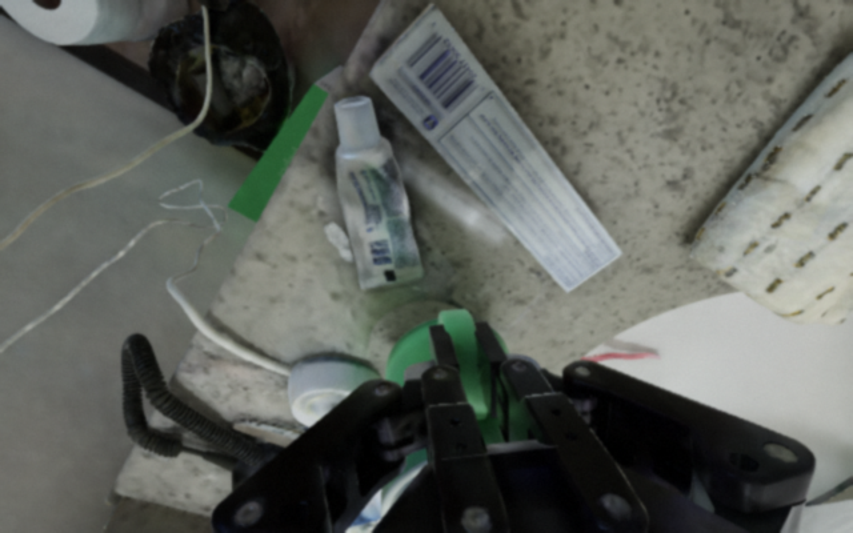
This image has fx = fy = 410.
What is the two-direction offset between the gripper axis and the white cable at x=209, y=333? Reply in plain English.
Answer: Aligning the claw with the white cable at x=209, y=333 in the tool frame takes 13.1 cm left and 2.0 cm down.
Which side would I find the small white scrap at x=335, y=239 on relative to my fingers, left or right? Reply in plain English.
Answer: left
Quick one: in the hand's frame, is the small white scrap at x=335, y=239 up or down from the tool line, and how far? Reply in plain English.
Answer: Estimate: 3.4 cm up.
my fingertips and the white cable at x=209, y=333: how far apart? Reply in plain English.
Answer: Distance is 14.9 cm.
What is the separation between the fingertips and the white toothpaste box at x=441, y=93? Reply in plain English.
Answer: 10.2 cm, roughly.
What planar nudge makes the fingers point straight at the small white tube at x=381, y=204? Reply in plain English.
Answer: 3.2 cm left and 5.5 cm up, then it's aligned.
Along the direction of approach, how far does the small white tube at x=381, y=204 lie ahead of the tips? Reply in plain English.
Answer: 4.4 cm or so.
